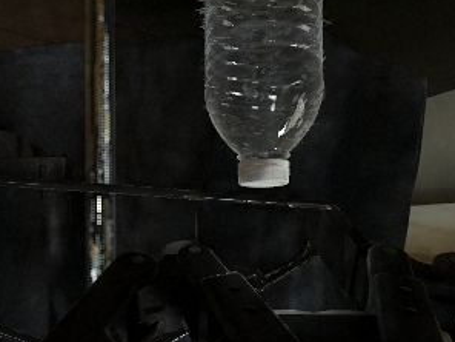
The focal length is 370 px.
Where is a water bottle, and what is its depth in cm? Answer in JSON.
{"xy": [243, 13], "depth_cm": 18.2}
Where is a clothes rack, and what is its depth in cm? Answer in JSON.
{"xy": [100, 63], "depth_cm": 28.9}
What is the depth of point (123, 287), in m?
0.104
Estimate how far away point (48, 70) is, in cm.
37.0
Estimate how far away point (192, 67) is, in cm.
39.4
